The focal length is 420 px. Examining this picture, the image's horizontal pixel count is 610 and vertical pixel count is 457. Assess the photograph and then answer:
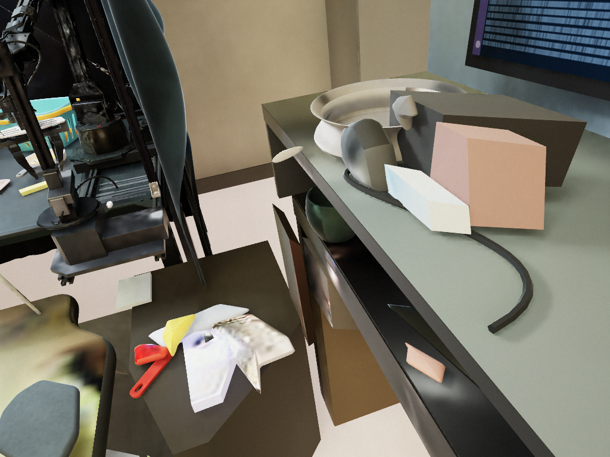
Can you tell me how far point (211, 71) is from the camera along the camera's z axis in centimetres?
233.4

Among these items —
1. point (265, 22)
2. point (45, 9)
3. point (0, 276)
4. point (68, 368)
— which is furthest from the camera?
point (265, 22)

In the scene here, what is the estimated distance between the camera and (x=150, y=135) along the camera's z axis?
121.6 cm

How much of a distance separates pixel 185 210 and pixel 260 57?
3.425 feet

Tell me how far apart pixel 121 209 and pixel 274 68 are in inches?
66.89

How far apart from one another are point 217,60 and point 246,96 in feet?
0.845

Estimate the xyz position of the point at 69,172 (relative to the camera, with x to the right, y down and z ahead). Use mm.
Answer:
(-442, -106, 787)

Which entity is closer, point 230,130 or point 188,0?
point 188,0

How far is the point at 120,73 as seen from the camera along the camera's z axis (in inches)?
33.62

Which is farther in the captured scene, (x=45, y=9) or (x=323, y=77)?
(x=323, y=77)

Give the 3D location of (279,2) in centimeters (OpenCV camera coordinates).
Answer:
(-13.6, -122.2, 226.1)

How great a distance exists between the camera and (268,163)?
2710 mm

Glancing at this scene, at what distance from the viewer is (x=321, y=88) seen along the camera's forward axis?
257.4cm

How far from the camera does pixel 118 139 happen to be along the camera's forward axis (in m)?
1.188

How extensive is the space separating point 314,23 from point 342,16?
0.281 meters

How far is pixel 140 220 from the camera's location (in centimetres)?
81.9

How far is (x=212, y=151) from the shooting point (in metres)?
2.567
